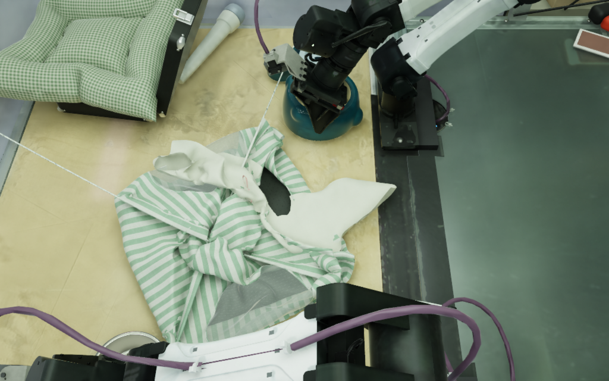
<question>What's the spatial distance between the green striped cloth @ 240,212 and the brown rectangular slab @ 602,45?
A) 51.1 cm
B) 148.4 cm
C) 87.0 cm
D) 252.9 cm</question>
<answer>C</answer>
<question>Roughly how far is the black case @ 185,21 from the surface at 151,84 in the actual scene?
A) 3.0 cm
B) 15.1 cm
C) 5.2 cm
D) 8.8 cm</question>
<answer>B</answer>
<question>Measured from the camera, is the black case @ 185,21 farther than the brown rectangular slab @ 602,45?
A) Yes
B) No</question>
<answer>B</answer>
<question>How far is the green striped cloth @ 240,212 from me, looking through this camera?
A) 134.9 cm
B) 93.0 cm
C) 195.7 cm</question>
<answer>B</answer>
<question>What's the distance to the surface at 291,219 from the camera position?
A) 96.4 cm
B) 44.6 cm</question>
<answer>A</answer>
